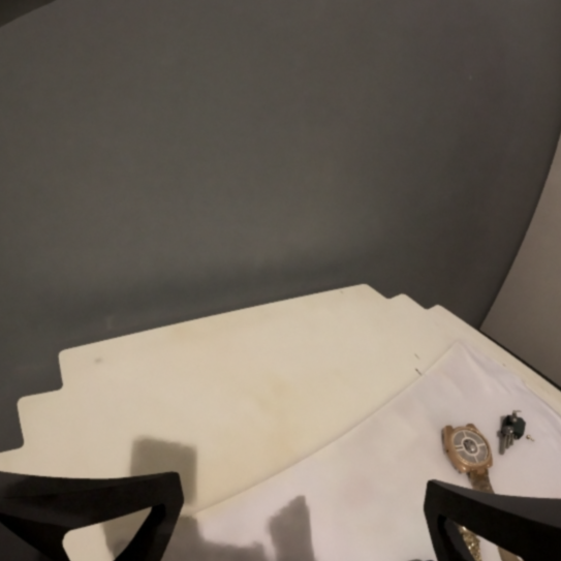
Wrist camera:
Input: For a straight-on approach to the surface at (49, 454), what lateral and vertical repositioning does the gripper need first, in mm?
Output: Left: 220 millimeters, then down: 60 millimeters
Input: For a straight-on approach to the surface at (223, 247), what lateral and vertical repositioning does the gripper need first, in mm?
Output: Left: 119 millimeters, then up: 142 millimeters
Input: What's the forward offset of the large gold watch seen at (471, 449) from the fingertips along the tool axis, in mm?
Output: 175 millimeters
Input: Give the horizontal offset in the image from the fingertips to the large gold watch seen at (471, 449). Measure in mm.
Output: Right: 160 millimeters
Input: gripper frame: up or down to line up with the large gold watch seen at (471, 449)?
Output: Down
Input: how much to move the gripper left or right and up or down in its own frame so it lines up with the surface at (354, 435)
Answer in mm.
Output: Right: 38 millimeters, then down: 56 millimeters
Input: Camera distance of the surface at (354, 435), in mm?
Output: 267 millimeters
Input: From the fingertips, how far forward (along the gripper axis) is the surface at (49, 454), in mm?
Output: 67 millimeters
